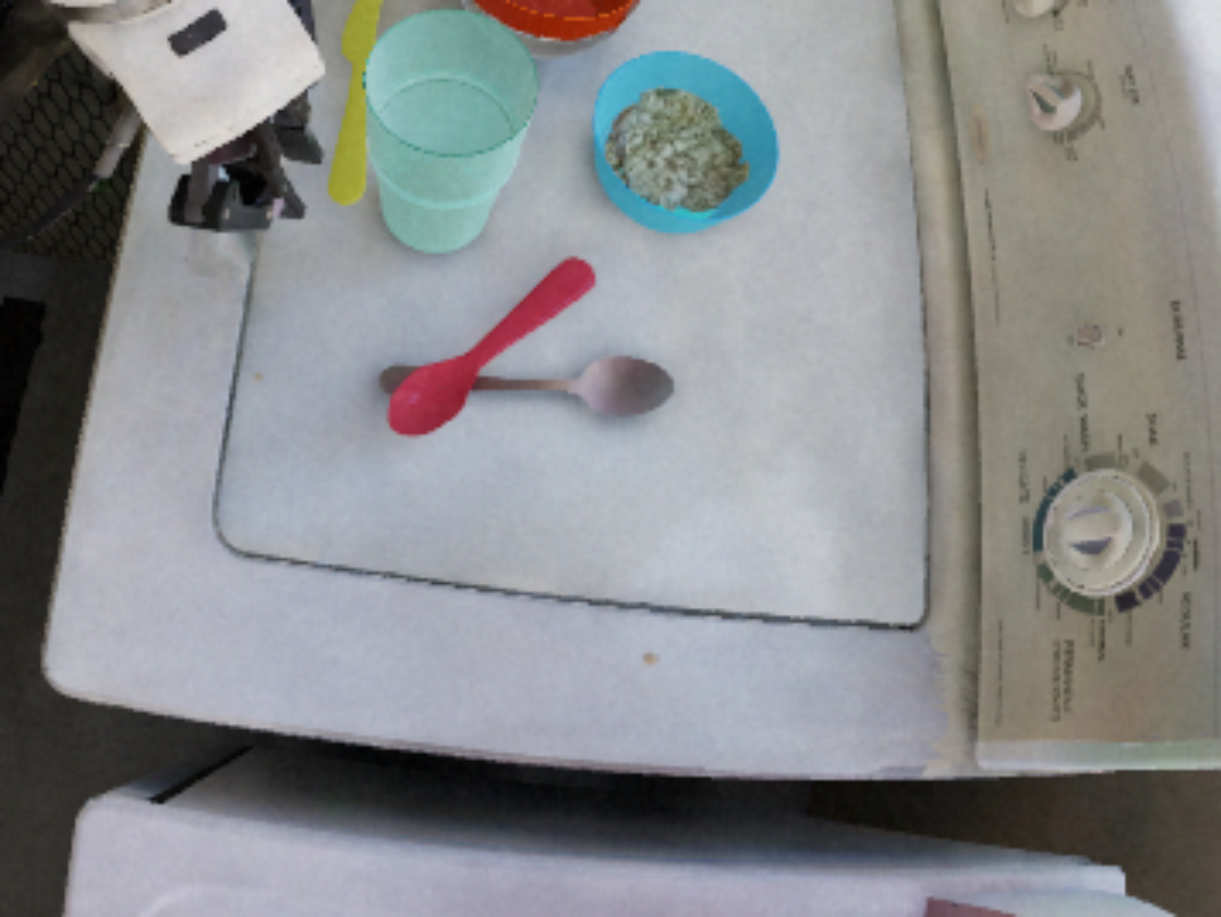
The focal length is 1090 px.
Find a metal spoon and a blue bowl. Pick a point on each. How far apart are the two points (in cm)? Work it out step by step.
Metal spoon: at (610, 378), depth ≈ 62.9 cm
Blue bowl: at (689, 73), depth ≈ 67.1 cm
Offset in the image plane ≈ 20.1 cm
Depth offset = 67.1 - 62.9 = 4.2 cm
Straight-line distance = √(offset in the image plane² + depth offset²) = √(20.1² + 4.2²) = 20.5 cm
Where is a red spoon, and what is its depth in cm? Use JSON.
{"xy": [422, 408], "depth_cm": 60.7}
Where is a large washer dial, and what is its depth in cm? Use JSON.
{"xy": [1099, 538], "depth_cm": 52.6}
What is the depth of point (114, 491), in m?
0.58
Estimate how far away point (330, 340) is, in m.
0.62
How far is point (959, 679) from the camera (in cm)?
59.6
